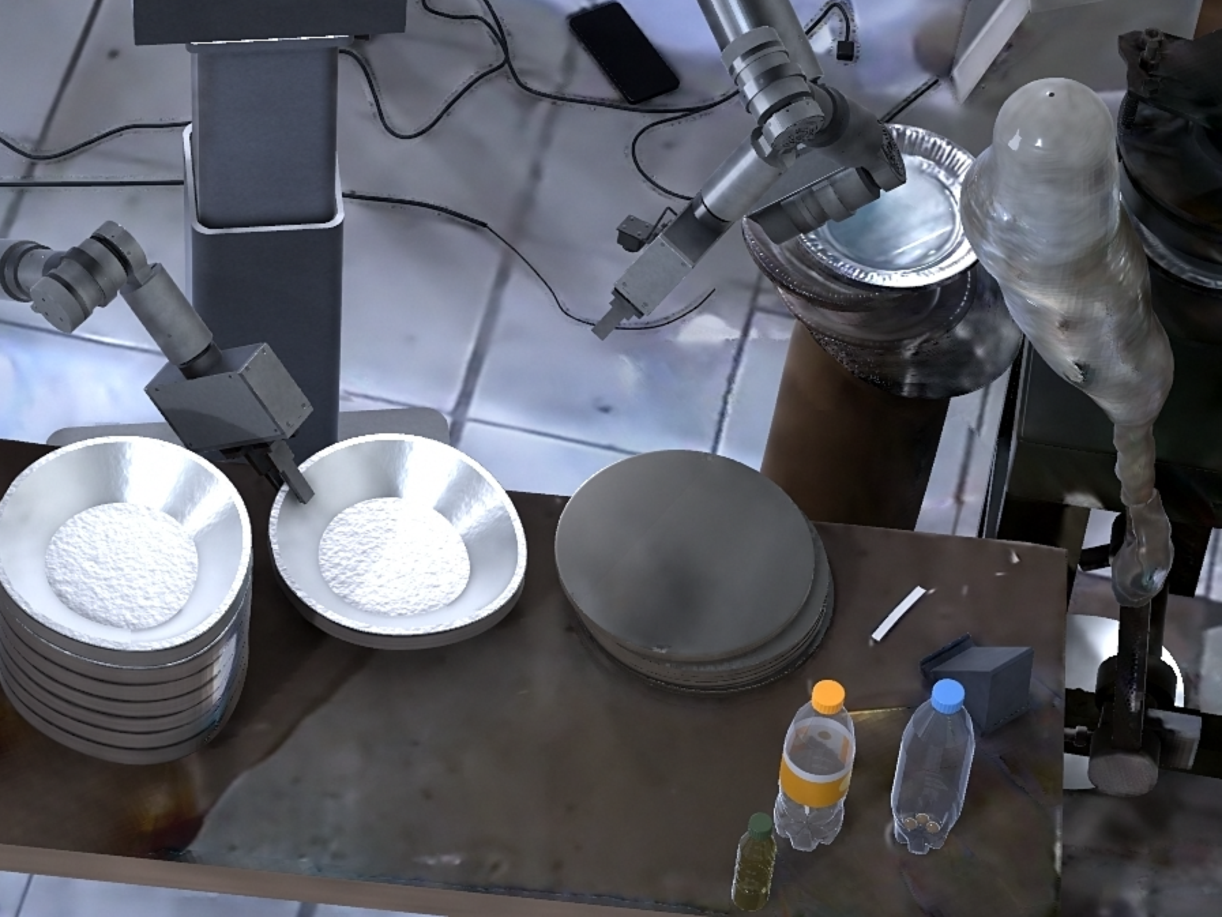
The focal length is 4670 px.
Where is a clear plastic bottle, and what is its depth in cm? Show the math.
Pixel: (913, 795)
Endpoints: (897, 759), (969, 773)
Span in pixels = sqrt((969 - 897)**2 + (773 - 759)**2) = 73 px
Physical span ~ 6.6 cm
Distance from the camera = focal length * physical span / span in pixels = 4670 * 6.6 / 73 = 422.2 cm
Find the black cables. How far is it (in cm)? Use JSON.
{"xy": [507, 59], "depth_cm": 605.4}
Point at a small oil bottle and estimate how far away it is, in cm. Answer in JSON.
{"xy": [752, 876], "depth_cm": 423.9}
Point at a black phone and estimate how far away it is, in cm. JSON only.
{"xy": [624, 47], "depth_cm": 607.4}
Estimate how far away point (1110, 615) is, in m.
5.533
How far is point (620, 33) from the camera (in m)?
6.089
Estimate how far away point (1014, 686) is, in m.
4.398
